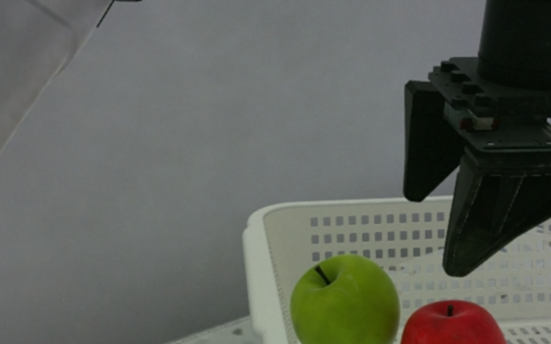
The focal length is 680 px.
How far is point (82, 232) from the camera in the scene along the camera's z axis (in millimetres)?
544

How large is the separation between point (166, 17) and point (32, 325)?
0.269m

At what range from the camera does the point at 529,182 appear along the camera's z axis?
359mm

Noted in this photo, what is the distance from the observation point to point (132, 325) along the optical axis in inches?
23.18

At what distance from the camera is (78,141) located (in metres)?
0.526

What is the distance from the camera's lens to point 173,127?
57.2cm

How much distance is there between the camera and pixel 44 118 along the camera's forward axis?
50.8cm

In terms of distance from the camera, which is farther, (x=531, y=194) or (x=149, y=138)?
(x=149, y=138)

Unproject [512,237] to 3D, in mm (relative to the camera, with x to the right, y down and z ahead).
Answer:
(128, 35, 370)

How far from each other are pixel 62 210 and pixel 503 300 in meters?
0.389

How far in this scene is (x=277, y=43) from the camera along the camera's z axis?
0.616m

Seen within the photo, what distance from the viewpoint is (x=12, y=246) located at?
513 mm

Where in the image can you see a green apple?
[362, 315]

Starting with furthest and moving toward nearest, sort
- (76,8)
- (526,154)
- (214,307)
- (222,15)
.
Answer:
(214,307)
(222,15)
(526,154)
(76,8)

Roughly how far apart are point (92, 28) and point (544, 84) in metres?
0.254

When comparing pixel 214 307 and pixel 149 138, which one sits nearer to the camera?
pixel 149 138

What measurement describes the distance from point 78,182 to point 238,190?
0.152 m

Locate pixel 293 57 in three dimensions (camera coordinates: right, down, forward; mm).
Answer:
(17, -106, 630)
